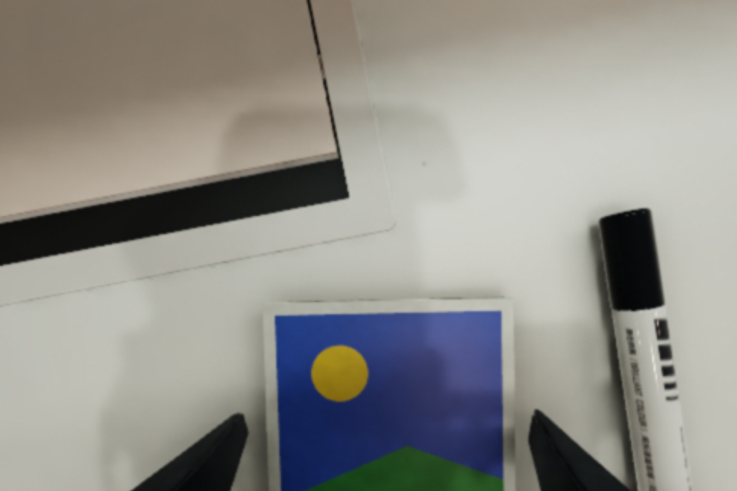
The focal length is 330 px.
- Does the beige rectangular panel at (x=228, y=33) lie closer than 200 mm to the tips of the claw?
= Yes.
- how far do the fingers have to go forward to get to the marker at (x=635, y=334)
Report lengths in millimetres.
= 11
- Vertically, in the gripper's view, how far is the spot at (x=15, y=233) from the jaws' center line in millimetres? Count down as positive.
= -53
- how far ahead along the gripper direction is the spot at (x=82, y=142)
Report lengths in millimetres.
= 46
- The marker at (x=635, y=334) sideways from the fingers: how far in millimetres? Count right as positive.
= 77
